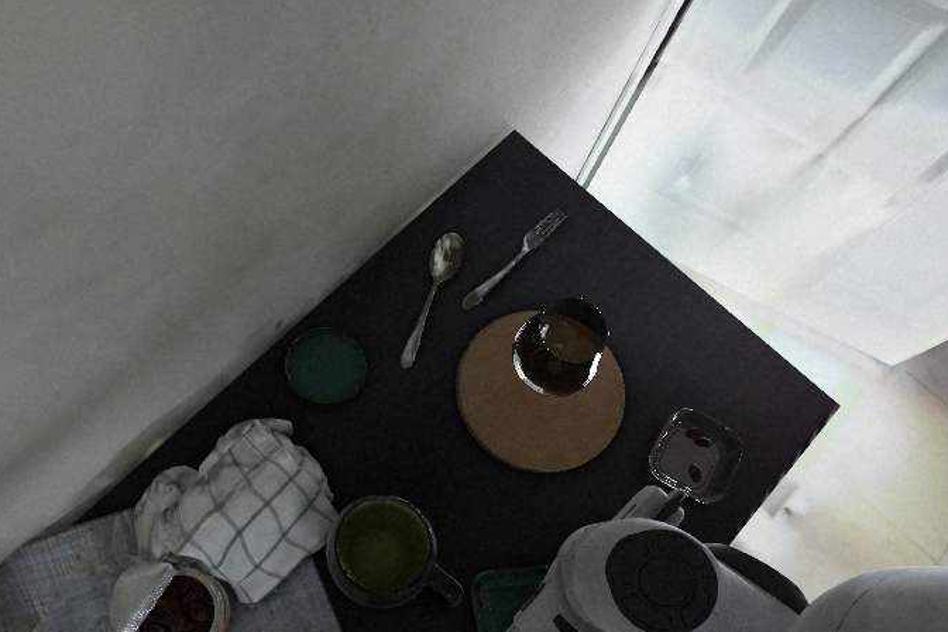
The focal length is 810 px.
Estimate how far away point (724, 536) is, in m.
0.855
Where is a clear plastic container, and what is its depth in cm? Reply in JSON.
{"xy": [715, 473], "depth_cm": 87.5}
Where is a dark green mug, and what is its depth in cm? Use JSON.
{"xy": [363, 543], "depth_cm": 82.1}
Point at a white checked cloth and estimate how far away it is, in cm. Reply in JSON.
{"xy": [284, 505], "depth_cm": 79.0}
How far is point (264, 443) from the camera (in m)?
0.801
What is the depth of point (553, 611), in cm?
66.8
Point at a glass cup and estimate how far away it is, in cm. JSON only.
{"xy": [579, 343], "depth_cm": 88.2}
